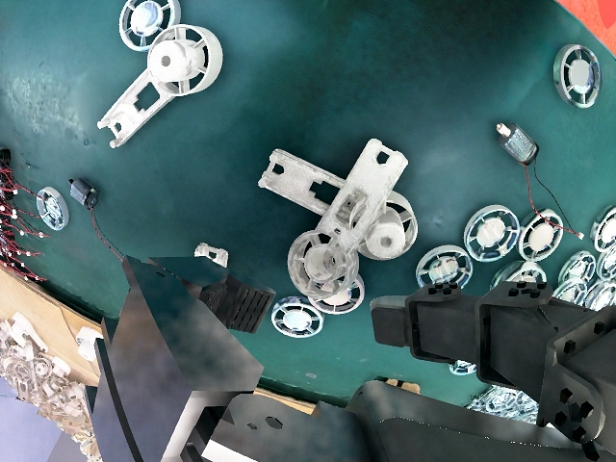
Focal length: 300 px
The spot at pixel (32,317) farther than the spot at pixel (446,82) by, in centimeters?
15.7 cm
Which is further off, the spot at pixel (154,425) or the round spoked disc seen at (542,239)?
The round spoked disc seen at (542,239)
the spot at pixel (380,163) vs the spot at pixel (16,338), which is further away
The spot at pixel (16,338)
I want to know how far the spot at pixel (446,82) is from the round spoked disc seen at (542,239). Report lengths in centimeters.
12.5 cm
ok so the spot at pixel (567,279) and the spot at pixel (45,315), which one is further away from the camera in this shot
The spot at pixel (45,315)
